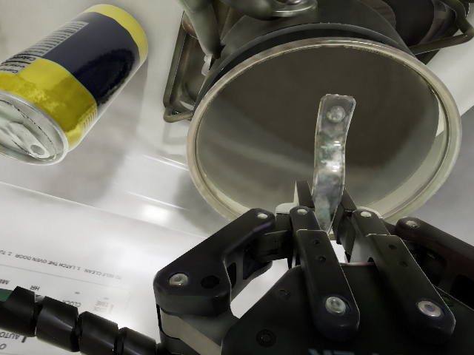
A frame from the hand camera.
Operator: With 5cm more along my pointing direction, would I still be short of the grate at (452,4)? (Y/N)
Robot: Y.
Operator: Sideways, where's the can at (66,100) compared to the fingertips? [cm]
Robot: 14.8cm left.
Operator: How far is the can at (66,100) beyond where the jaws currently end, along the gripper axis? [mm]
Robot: 9mm.
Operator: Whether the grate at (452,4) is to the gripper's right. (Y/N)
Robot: Y.
